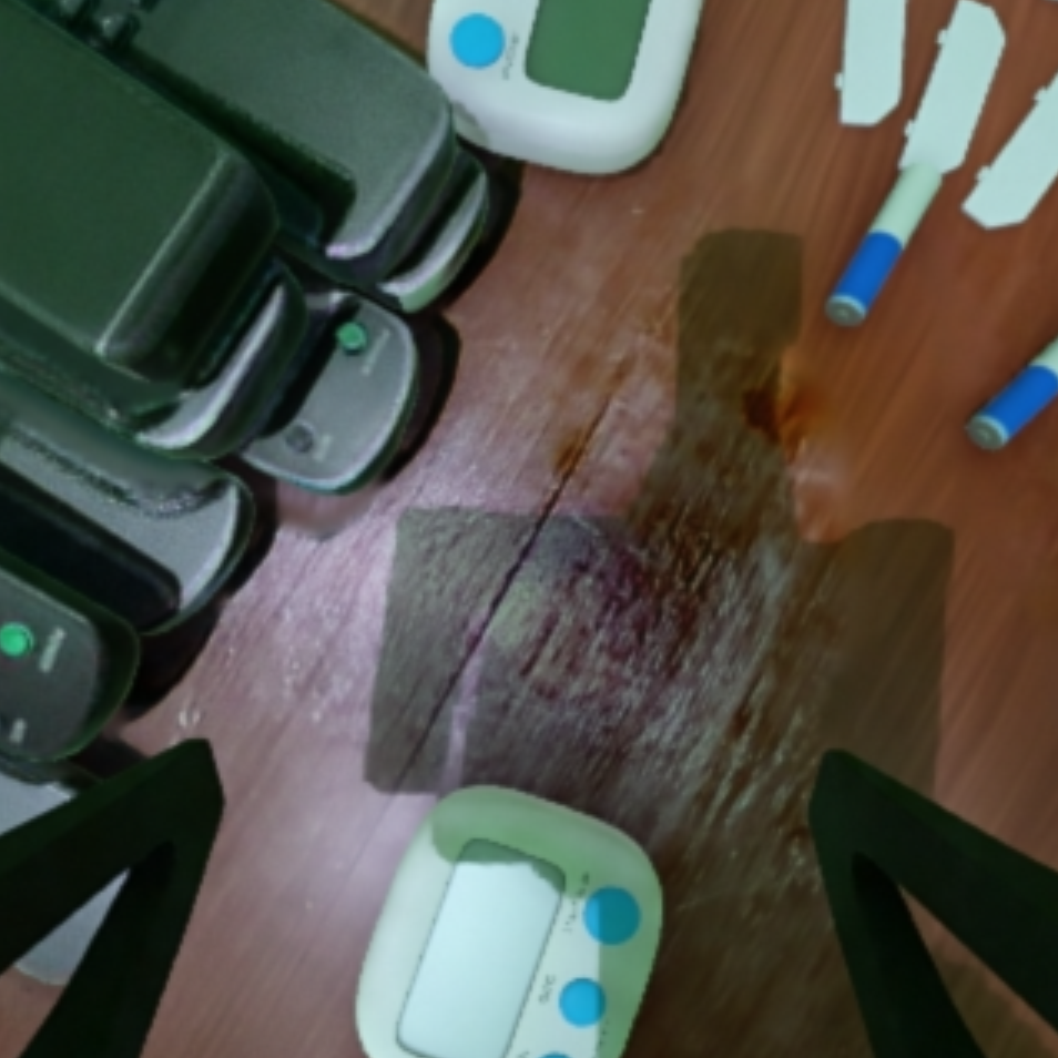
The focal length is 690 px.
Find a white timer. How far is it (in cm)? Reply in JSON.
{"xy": [540, 913], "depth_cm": 16.4}
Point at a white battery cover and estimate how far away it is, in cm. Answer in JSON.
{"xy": [883, 28], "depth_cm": 19.0}
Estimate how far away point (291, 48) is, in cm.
14.9
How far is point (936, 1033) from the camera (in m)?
0.08
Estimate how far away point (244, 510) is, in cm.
17.2
